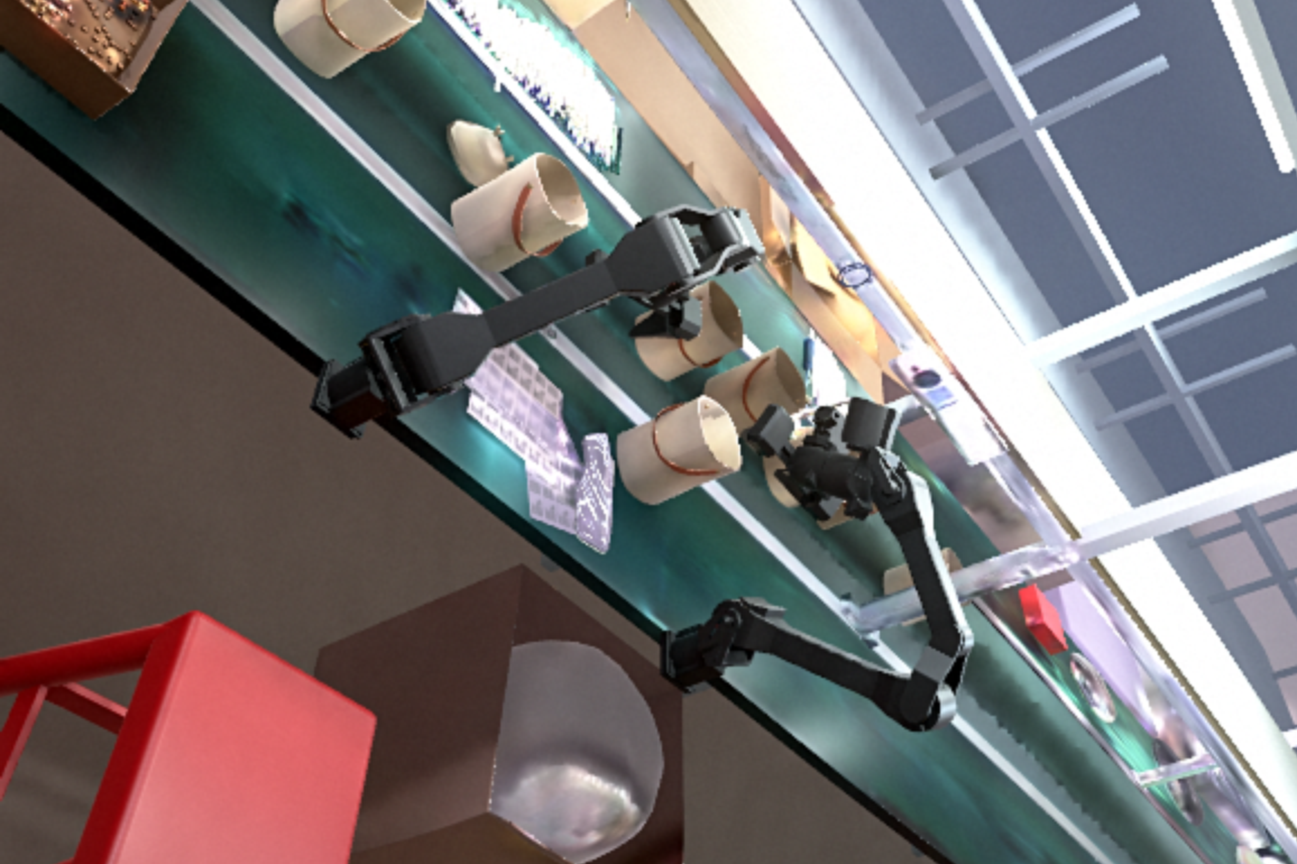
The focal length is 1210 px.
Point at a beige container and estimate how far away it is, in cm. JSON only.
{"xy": [537, 205], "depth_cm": 153.0}
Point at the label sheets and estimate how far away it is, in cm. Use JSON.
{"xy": [535, 396], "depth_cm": 157.3}
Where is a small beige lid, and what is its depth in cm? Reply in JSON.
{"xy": [470, 142], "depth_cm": 166.7}
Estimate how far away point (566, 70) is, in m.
2.09
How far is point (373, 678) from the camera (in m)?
1.95
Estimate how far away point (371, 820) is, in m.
1.75
